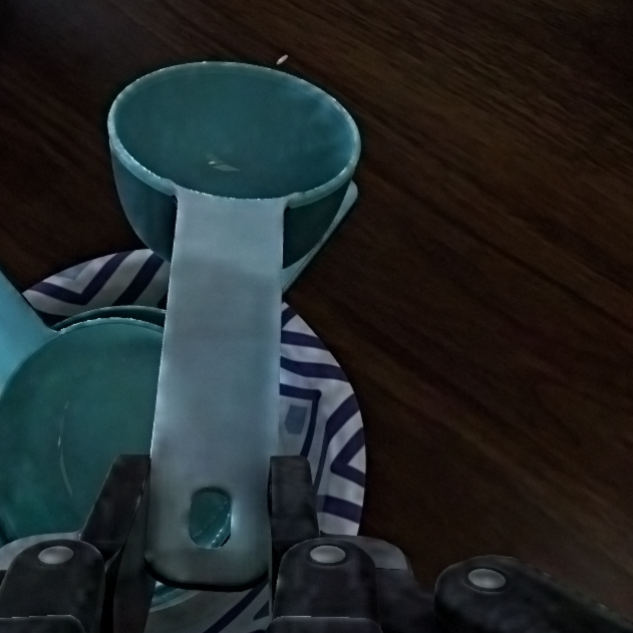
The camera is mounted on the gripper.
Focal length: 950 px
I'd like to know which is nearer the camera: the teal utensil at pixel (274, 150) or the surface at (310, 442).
the teal utensil at pixel (274, 150)

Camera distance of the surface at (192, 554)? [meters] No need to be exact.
0.15 metres

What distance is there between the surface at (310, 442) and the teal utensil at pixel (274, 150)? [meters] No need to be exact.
0.11 metres

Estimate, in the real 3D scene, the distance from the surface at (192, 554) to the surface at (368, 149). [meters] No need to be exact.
0.26 metres

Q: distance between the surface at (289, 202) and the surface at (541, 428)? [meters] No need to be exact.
0.17 metres

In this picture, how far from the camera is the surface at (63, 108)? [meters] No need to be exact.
0.40 metres

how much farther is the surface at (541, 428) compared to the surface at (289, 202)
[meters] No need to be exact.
0.13 metres

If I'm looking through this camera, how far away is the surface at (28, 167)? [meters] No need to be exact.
0.39 metres

